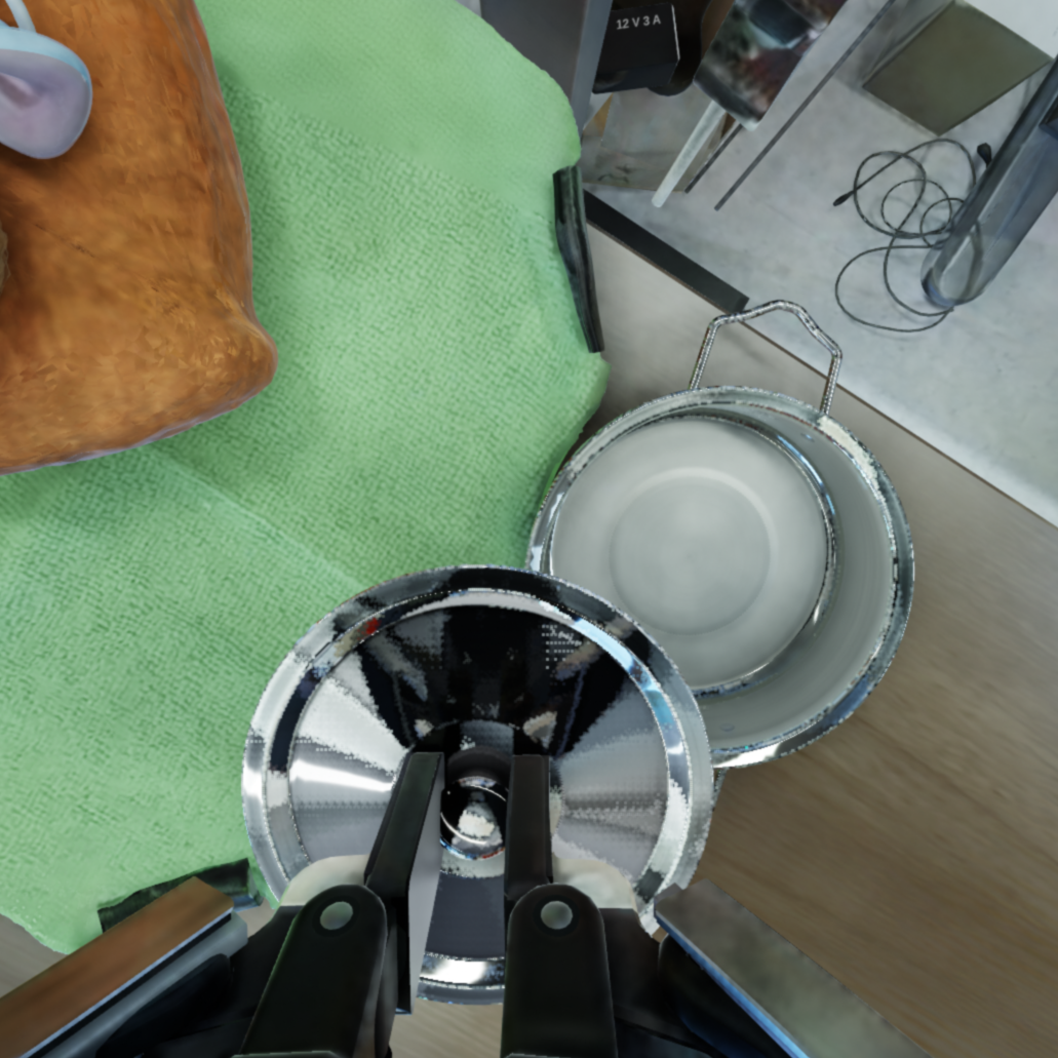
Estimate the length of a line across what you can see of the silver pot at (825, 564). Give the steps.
Real size: about 9.7 cm
Edges: (641, 404), (867, 697)
Size in pixels = sqrt((867 - 641)^2 + (697 - 404)^2) = 370 px
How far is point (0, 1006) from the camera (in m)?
0.068
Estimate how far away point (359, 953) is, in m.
0.078
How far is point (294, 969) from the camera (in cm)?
7.7
